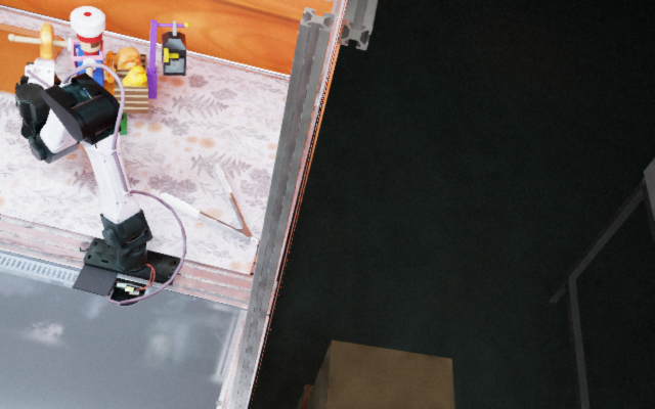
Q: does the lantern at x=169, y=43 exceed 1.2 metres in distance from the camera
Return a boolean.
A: True
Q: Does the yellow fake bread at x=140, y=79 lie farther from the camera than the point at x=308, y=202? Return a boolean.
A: False
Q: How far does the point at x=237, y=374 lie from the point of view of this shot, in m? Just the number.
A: 1.19
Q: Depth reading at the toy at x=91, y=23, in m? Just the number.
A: 1.51
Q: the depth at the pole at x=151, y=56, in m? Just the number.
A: 1.65
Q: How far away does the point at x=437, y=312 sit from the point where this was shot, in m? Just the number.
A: 2.51
